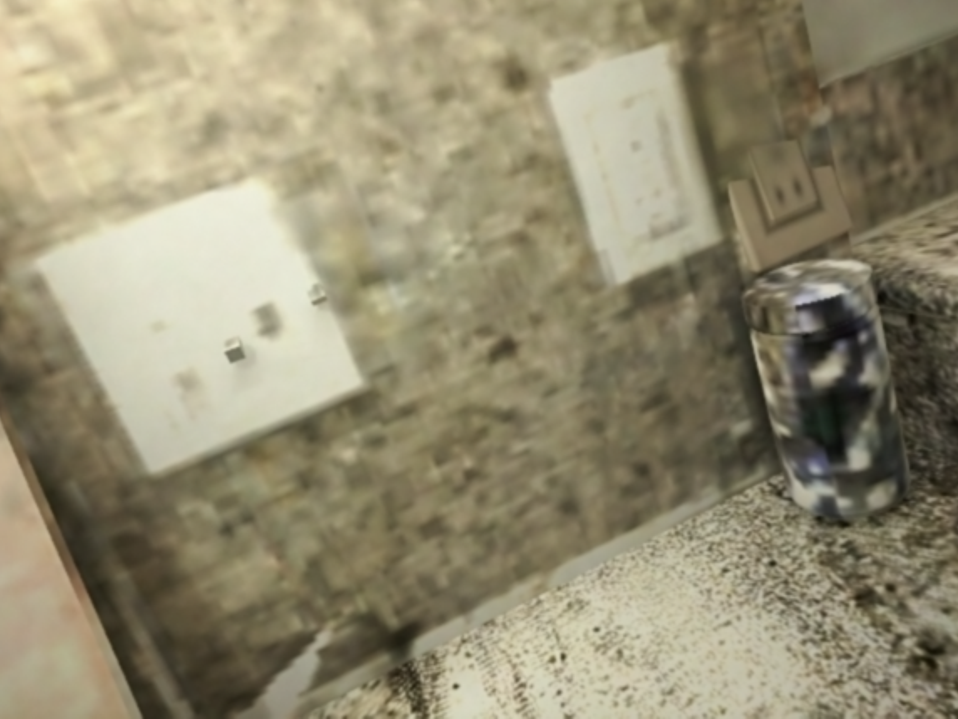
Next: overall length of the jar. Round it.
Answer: 0.14 m
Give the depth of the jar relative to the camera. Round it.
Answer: 0.34 m
